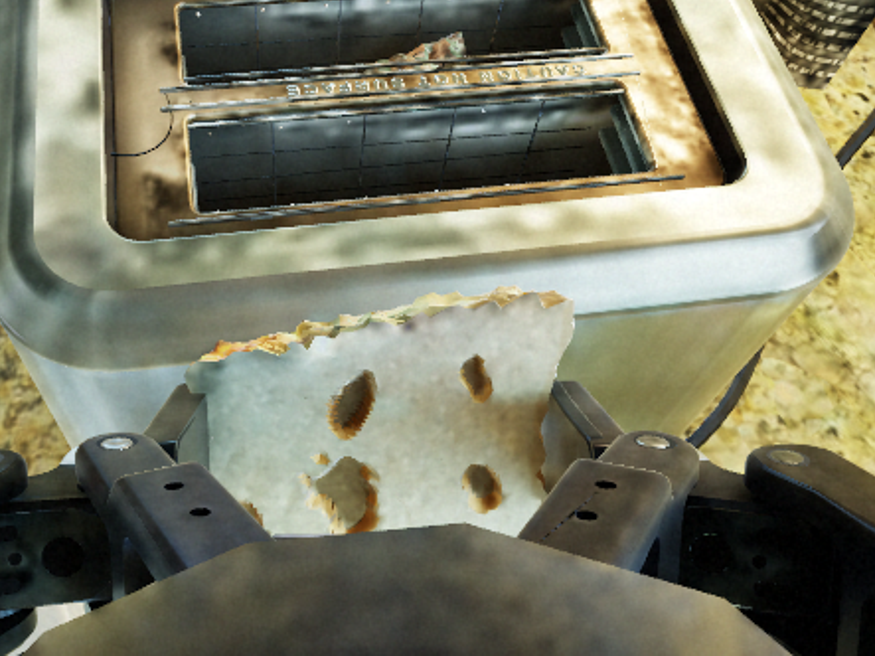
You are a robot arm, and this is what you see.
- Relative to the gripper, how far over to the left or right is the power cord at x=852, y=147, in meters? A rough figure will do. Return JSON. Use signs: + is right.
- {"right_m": 0.22}
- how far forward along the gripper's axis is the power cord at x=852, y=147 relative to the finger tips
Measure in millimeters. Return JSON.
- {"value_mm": 250}
